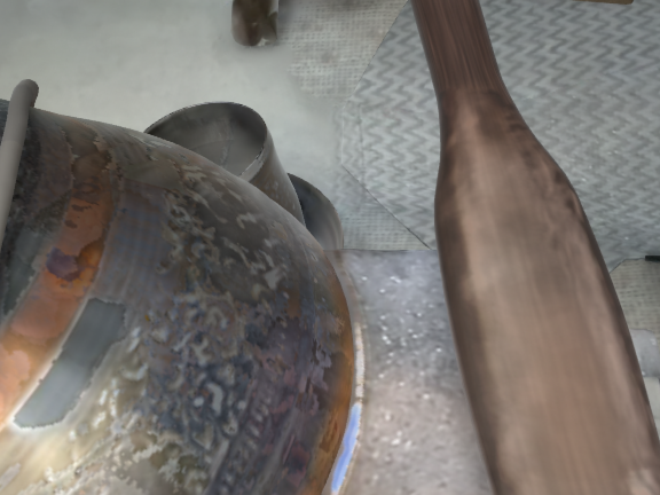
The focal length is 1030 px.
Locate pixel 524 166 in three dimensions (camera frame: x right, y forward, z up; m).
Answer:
(0.068, 0.360, 0.028)

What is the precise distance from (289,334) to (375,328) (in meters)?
0.04

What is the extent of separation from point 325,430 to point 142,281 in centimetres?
7.4

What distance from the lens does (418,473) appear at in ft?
1.04

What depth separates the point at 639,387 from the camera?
30.3cm

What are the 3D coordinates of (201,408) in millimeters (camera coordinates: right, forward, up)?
(-36, 291, -46)

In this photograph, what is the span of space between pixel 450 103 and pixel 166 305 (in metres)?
0.15

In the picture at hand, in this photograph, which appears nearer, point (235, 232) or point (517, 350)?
point (517, 350)

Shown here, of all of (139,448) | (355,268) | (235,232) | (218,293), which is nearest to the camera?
(139,448)

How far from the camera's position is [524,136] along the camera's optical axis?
37.2 centimetres

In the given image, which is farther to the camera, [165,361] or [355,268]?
[355,268]

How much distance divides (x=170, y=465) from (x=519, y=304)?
11.9 cm

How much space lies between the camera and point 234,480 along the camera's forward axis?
294 mm

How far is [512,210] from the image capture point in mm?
348

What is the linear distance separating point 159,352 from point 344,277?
100 mm

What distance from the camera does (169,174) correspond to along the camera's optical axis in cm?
33.9

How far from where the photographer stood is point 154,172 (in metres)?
0.34

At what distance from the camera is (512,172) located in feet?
1.18

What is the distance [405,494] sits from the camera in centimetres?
31.2

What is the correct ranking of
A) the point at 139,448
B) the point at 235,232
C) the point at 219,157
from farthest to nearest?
the point at 219,157 > the point at 235,232 > the point at 139,448

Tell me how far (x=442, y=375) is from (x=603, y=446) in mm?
66

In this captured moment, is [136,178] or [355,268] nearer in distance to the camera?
[136,178]

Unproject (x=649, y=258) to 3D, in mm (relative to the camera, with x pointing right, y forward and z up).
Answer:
(267, 857, -9)
